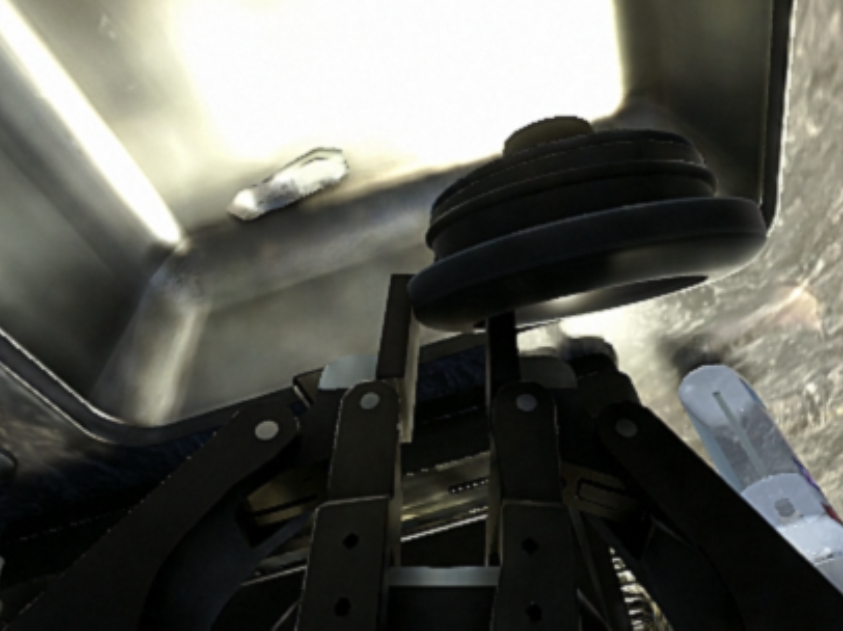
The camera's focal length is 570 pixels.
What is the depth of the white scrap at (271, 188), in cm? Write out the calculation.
Physical size ≈ 9.4 cm
Endpoints: (226, 209), (344, 157)
Size in the image = sqrt((344 - 226)^2 + (209 - 157)^2) = 129 px
Distance = focal length * physical size / size in the image = 570 * 9.4 / 129 = 41.5 cm
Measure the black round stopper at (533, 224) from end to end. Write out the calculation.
Physical size ≈ 6.8 cm
Endpoints: (431, 249), (718, 180)
Size in the image = sqrt((718 - 431)^2 + (249 - 180)^2) = 295 px
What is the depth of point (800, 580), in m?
0.086
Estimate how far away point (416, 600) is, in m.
0.086
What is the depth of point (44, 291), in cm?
31.1
